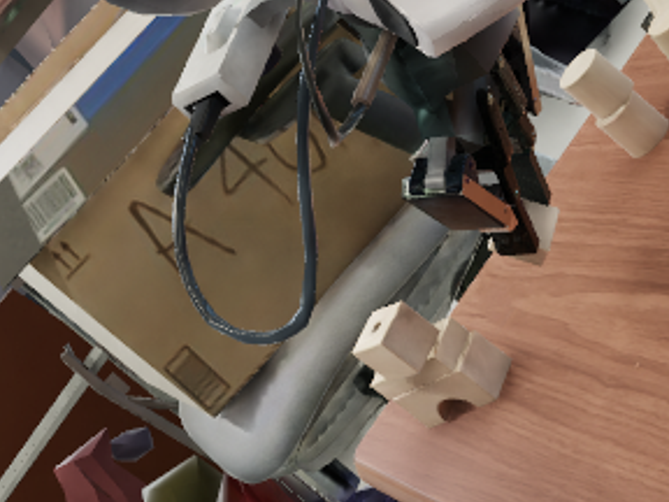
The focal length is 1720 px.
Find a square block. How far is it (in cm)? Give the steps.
Location: (396, 356)
Endpoints: (380, 373), (412, 309)
Apparent size = sqrt((412 - 380)^2 + (373 - 309)^2) = 72 px
True size ≈ 4.1 cm
Distance from the camera = focal length * true size / apparent size = 1720 * 4.1 / 72 = 97.9 cm
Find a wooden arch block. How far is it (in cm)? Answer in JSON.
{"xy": [472, 370], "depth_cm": 92.9}
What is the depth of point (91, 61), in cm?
201.2
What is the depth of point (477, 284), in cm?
105.9
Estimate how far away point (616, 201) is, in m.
0.971
